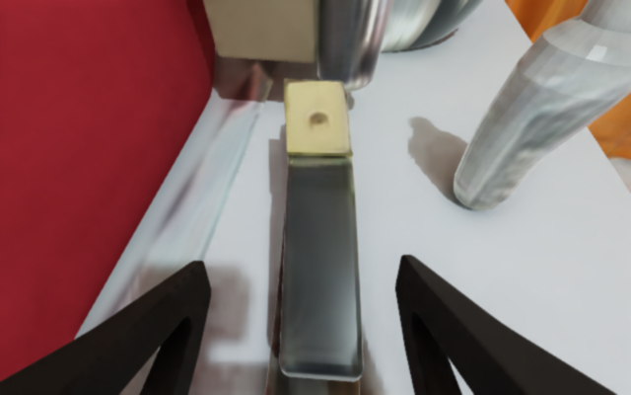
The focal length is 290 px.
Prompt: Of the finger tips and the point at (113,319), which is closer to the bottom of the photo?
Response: the point at (113,319)

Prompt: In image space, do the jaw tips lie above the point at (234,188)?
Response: no

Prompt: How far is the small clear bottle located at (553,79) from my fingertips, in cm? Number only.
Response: 10

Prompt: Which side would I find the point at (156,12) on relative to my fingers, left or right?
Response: left

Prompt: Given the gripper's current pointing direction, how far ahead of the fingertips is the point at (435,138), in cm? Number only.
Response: 12

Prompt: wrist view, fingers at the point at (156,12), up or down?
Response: up

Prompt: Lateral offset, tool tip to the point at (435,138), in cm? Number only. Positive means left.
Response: -8

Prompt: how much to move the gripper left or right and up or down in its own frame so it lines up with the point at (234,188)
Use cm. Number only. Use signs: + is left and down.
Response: 4, 2

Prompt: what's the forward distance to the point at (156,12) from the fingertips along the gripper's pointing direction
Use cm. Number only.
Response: 12

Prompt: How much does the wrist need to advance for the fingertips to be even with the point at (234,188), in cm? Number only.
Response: 8

